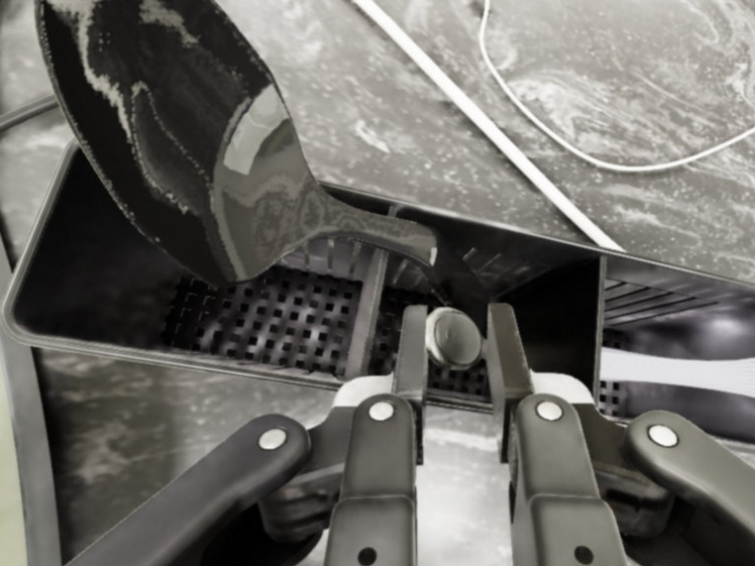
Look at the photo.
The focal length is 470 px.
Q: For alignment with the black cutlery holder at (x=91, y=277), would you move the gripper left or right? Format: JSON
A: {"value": "left"}
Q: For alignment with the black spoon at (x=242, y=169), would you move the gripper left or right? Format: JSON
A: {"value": "left"}
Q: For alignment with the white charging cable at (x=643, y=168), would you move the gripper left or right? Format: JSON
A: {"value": "right"}
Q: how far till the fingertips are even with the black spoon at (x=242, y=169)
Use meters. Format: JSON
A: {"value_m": 0.008}
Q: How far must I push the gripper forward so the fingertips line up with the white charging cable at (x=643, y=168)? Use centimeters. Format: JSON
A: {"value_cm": 19.3}
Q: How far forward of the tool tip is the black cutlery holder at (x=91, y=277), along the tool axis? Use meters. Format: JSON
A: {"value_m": 0.021}
